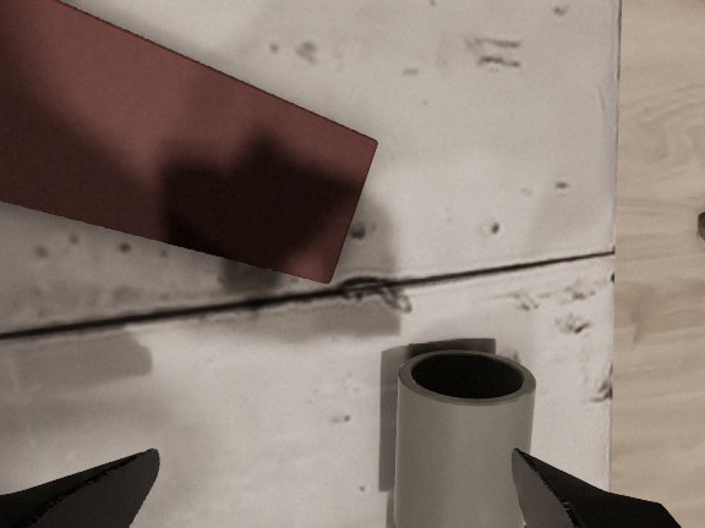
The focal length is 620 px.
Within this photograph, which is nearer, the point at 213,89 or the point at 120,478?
the point at 120,478

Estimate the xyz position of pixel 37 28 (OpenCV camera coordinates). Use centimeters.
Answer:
(-5.9, -4.4, 12.2)

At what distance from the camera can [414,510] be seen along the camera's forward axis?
15.0 cm

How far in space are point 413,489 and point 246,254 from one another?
68mm

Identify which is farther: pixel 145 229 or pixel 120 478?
pixel 145 229

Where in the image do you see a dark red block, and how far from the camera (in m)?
[92, 94], 0.127 m

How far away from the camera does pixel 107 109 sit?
12.8 centimetres

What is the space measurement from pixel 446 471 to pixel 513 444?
17 mm

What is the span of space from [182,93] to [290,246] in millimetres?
40

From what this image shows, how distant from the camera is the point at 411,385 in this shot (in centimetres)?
14.6

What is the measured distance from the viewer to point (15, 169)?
12.6 centimetres

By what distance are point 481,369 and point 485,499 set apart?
3.5cm

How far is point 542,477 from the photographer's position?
8.6 centimetres

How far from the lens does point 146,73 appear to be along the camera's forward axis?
12.9 centimetres

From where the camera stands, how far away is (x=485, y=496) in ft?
0.466

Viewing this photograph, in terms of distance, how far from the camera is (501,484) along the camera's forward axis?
5.62 inches

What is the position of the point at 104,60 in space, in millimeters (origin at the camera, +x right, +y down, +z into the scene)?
(-49, -40, 126)

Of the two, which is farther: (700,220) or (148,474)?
(700,220)
